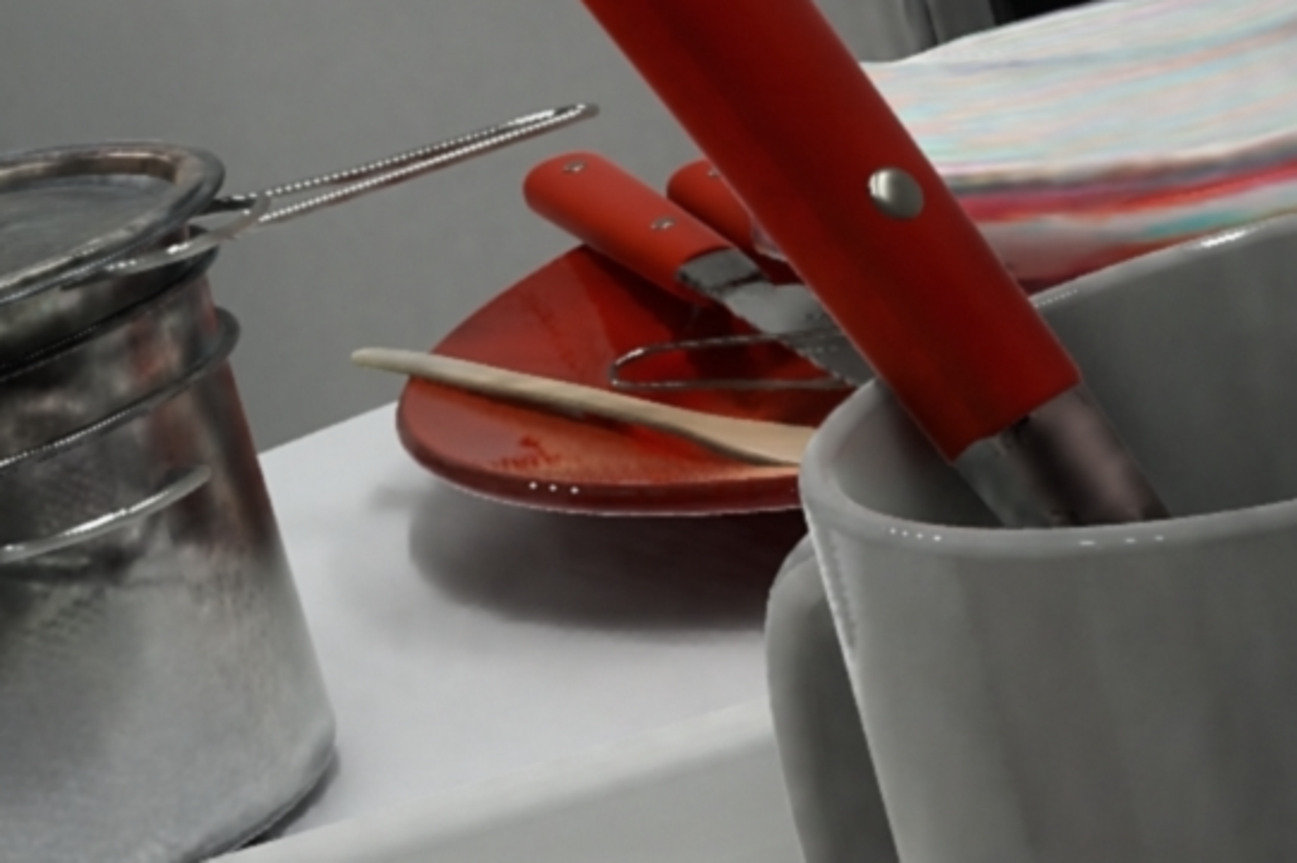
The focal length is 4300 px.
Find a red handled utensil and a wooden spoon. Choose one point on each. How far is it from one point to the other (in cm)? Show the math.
Red handled utensil: at (749, 27), depth ~ 34.8 cm
Wooden spoon: at (787, 449), depth ~ 69.0 cm
Offset across the image ~ 6.6 cm
Depth offset = 69.0 - 34.8 = 34.2 cm
Total distance = sqrt(offset across the image**2 + depth offset**2) = sqrt(6.6**2 + 34.2**2) = 34.8 cm
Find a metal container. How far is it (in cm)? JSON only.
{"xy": [135, 629], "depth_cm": 59.0}
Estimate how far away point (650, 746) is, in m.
0.51
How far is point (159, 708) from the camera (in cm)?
59.2
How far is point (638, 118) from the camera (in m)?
1.53
